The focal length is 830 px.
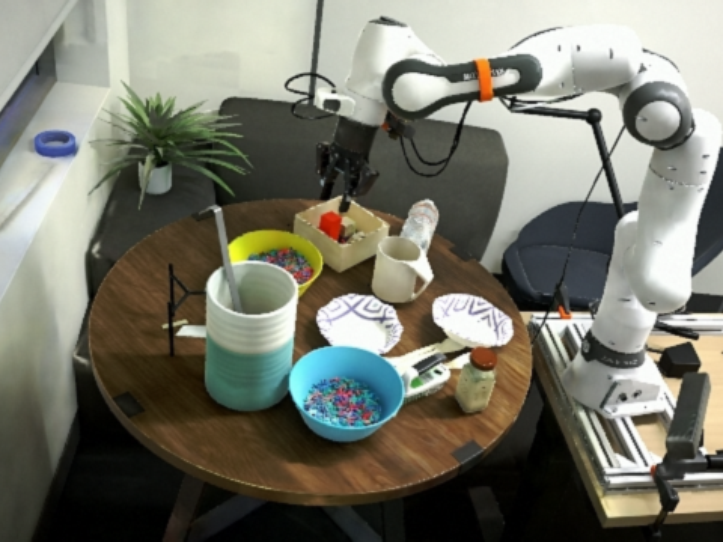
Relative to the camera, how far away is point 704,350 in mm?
1960

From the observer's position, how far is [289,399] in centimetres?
130.8

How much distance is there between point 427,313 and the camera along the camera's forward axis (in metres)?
1.522

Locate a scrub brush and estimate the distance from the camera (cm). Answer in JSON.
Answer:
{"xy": [420, 380], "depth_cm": 133.9}

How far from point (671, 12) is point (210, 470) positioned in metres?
2.163

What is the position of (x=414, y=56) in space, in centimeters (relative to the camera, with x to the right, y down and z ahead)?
(9.0, -36.1, 138.6)

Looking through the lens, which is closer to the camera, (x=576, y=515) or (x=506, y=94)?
(x=506, y=94)

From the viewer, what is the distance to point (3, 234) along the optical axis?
1861 mm

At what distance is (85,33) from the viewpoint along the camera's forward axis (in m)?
2.371

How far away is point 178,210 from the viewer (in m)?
2.491

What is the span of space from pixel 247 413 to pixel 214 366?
0.093 meters

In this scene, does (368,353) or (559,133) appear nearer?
(368,353)

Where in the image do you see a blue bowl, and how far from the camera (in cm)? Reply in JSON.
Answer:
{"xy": [335, 357], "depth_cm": 132.6}

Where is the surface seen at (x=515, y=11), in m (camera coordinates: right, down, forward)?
(0.488, -0.821, 2.589)

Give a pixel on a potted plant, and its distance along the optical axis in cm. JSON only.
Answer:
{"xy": [176, 133], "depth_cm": 241.8}

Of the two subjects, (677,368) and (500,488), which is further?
(500,488)

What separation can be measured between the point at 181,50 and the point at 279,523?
1.636 meters

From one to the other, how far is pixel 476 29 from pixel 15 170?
1.432 m

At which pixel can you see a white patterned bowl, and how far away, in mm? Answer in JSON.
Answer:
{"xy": [460, 324], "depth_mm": 1502}

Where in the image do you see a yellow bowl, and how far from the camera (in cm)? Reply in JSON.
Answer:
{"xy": [261, 241], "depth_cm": 155.2}

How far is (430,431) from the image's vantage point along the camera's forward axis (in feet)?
4.233

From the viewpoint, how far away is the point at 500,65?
1306 millimetres
